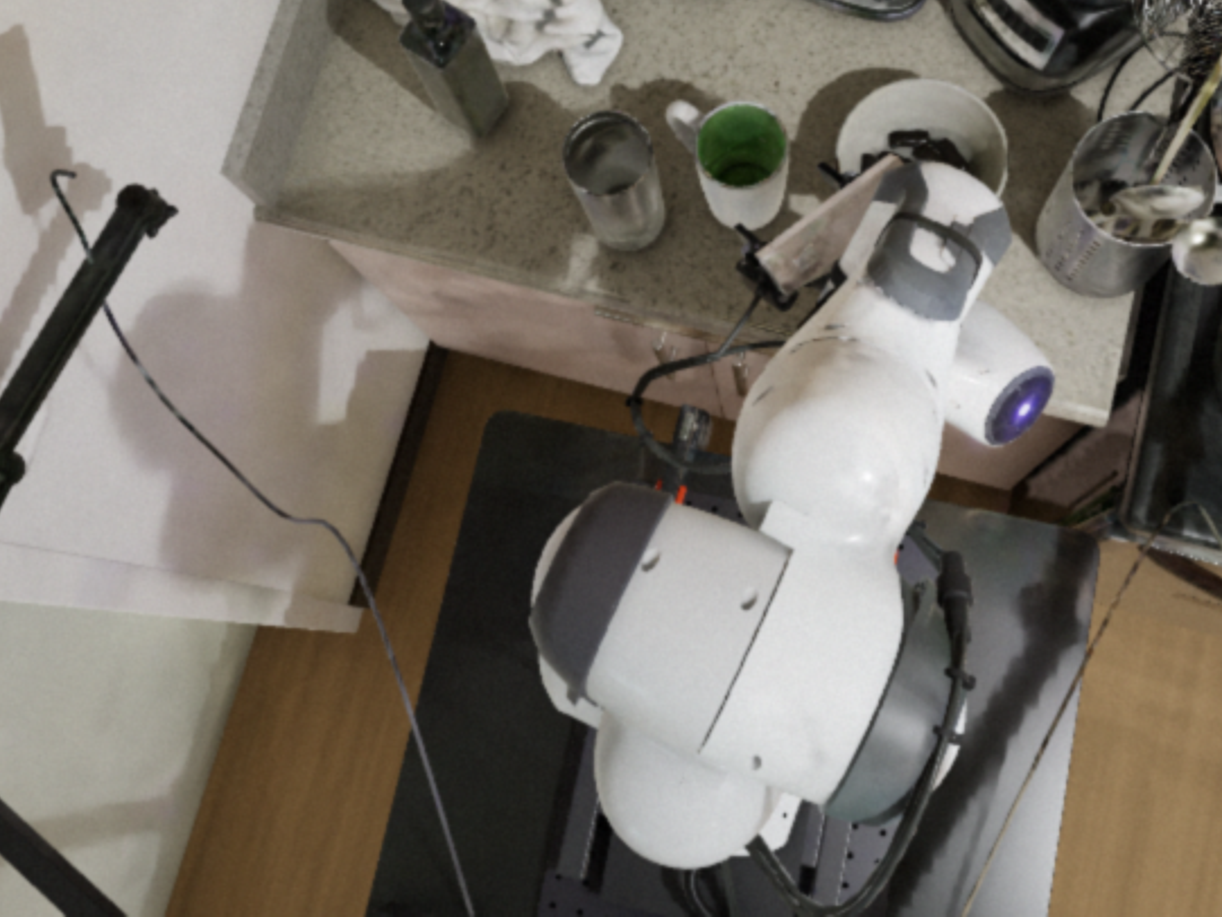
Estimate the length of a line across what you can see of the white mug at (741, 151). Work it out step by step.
Physical size ≈ 8.7 cm
Edges: (698, 174), (785, 130)
Size in pixels = √((785 − 698)² + (174 − 130)²) = 97 px
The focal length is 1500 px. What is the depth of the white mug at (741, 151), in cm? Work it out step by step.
Distance = focal length × physical size / size in pixels = 1500 × 8.7 / 97 = 134.5 cm
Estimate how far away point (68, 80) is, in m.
1.147
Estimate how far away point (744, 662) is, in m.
0.691
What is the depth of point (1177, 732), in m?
2.087
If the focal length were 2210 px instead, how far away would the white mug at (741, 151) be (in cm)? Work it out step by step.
Distance = focal length × physical size / size in pixels = 2210 × 8.7 / 97 = 198.2 cm
